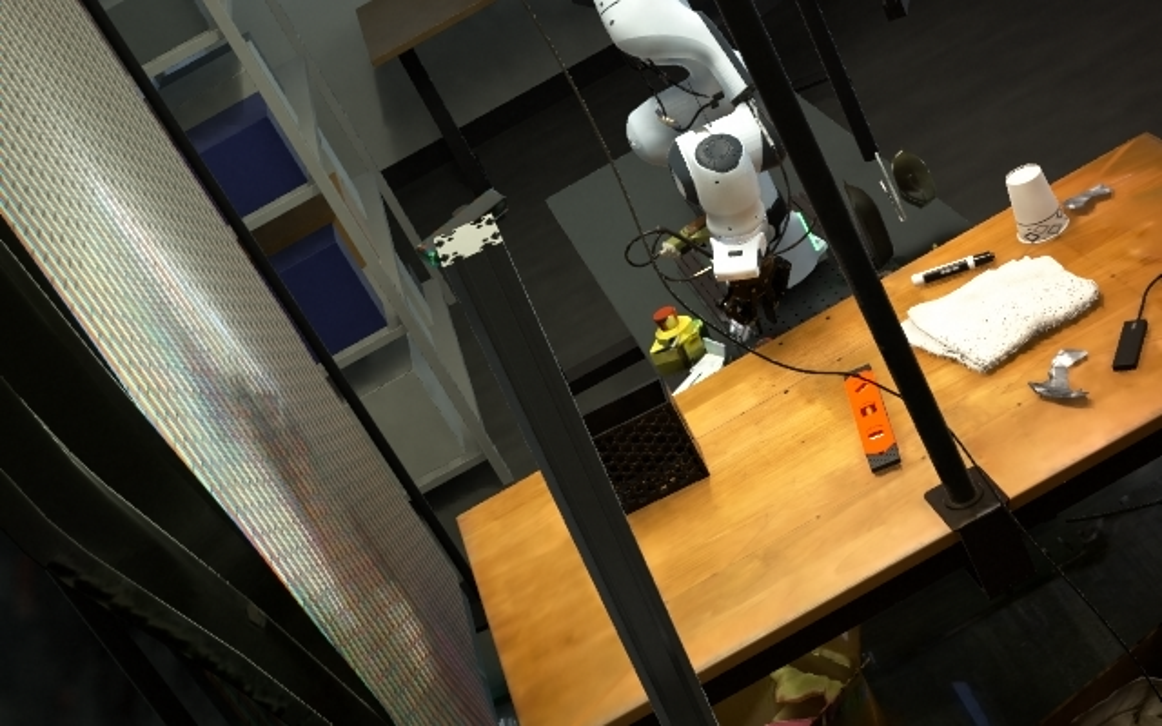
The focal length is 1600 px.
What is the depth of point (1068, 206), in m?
2.317
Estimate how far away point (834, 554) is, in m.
1.954
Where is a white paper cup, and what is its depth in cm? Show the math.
Position in the image: (1026, 206)
Opposite edges: (1030, 165), (1045, 241)
Apparent size = √((1045 - 1030)² + (241 - 165)²) = 77 px
Real size ≈ 11.1 cm
Depth = focal length · real size / apparent size = 1600 · 11.1 / 77 = 230.6 cm
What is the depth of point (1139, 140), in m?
2.404
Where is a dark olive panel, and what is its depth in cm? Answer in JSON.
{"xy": [879, 244], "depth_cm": 267.1}
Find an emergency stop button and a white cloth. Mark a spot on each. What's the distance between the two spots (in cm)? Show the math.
Emergency stop button: at (681, 338), depth ≈ 271.6 cm
White cloth: at (1039, 289), depth ≈ 218.9 cm
Difference in the image plane ≈ 46.0 cm
Depth difference = 271.6 - 218.9 = 52.7 cm
Straight-line distance = √(difference in the image plane² + depth difference²) = √(46.0² + 52.7²) = 70.0 cm
